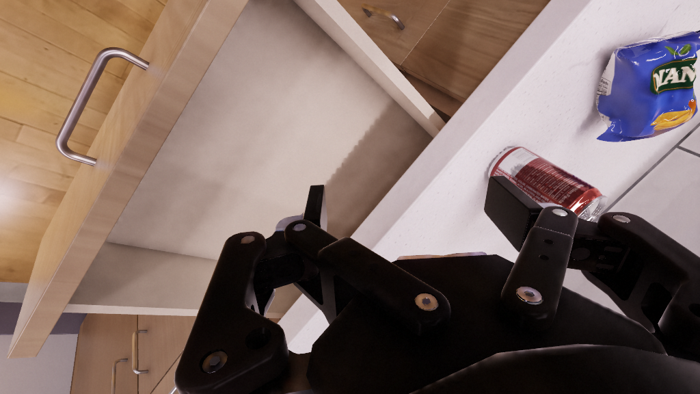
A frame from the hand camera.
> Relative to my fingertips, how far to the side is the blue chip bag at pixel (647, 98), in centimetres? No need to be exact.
I'd say 30 cm to the right.
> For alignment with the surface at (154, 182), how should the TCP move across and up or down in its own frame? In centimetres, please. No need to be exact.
Move 25 cm to the left and 7 cm down.
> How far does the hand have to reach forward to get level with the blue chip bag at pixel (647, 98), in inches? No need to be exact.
7 in in the pointing direction.
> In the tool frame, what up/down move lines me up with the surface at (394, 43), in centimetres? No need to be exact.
The gripper should go 7 cm up.
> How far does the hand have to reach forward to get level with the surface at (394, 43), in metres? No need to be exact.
That'd be 0.38 m.
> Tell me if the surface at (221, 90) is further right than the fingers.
no
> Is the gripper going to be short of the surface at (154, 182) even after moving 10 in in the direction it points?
no
